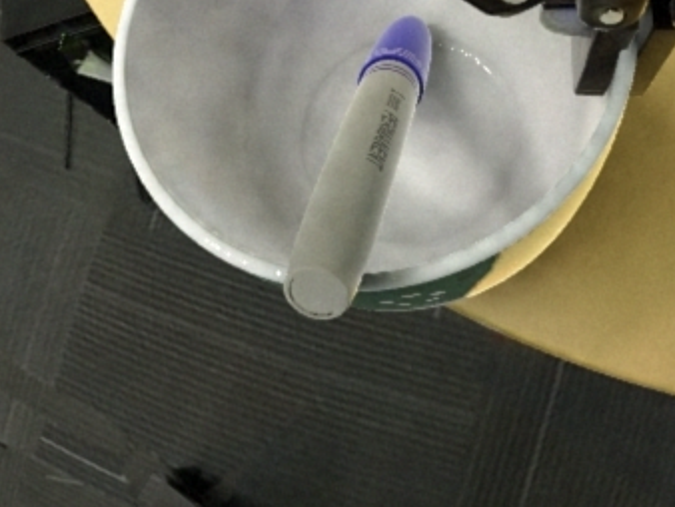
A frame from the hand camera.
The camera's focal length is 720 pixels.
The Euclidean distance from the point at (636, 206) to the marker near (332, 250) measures 5.4 in.
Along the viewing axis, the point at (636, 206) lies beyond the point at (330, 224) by 3.7 in.
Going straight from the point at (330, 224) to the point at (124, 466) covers 38.9 in.
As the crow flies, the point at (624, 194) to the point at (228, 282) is 32.9 in.
